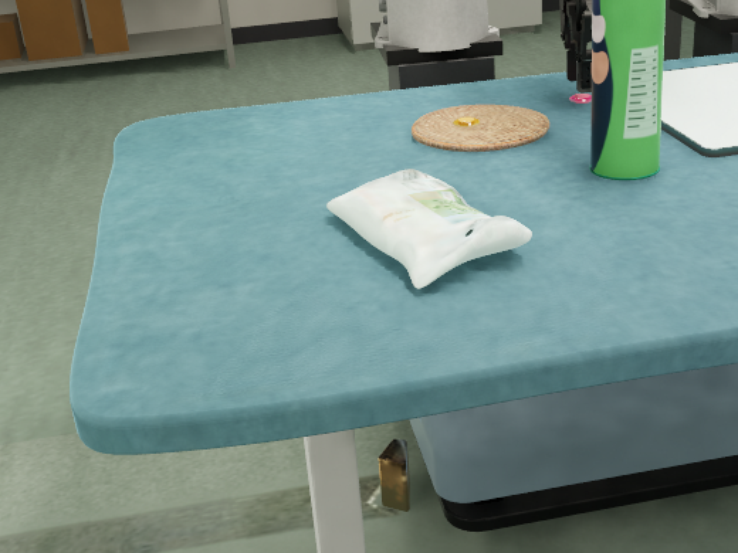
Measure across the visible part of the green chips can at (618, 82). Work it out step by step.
Real size ≈ 6.6 cm
Edge pixels: (592, 82), (662, 83)
Apparent size = √((662 - 592)² + (83 - 82)²) = 70 px
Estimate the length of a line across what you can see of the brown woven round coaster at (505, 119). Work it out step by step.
Real size ≈ 15.6 cm
Edge pixels: (411, 128), (549, 128)
Apparent size = 549 - 411 = 138 px
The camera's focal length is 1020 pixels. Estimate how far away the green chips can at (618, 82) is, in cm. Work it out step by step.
Depth = focal length · real size / apparent size = 1020 · 6.6 / 70 = 96.2 cm
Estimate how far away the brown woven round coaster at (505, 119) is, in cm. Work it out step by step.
Depth = focal length · real size / apparent size = 1020 · 15.6 / 138 = 115.3 cm
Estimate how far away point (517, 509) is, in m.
1.579
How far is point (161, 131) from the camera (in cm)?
124.5
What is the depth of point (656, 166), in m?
1.004
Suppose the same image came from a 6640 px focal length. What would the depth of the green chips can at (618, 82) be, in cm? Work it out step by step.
Depth = focal length · real size / apparent size = 6640 · 6.6 / 70 = 626.1 cm
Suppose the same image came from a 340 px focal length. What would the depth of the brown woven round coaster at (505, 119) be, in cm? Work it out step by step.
Depth = focal length · real size / apparent size = 340 · 15.6 / 138 = 38.4 cm
